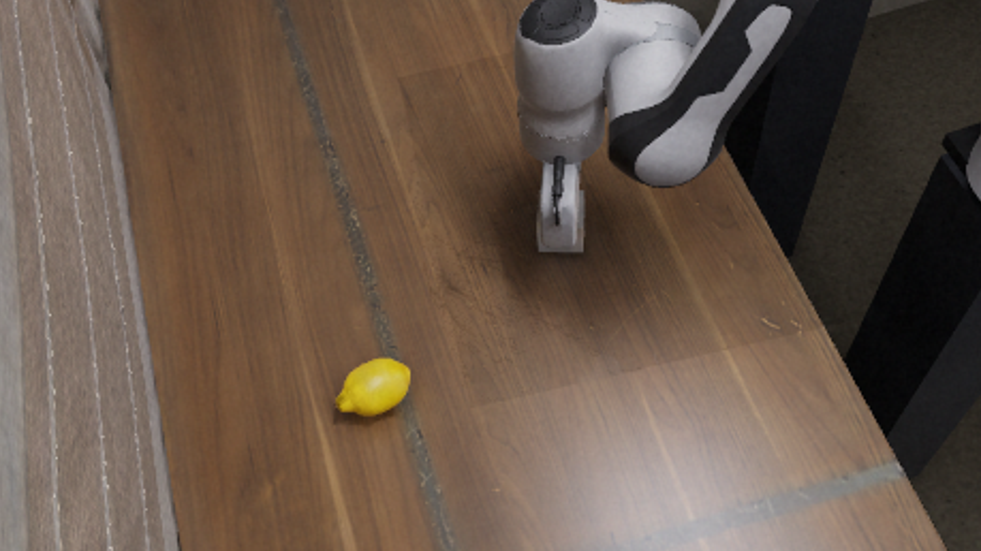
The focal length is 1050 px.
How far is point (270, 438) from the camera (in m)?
1.167
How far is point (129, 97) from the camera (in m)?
1.465
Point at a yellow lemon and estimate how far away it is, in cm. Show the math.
Pixel: (385, 374)
Opposite edges: (344, 387), (408, 387)
Span in pixels = 408 − 344 = 64 px
Actual span ≈ 6.9 cm
Depth = focal length × actual span ÷ span in pixels = 1050 × 6.9 ÷ 64 = 113.2 cm
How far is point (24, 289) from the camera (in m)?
0.877
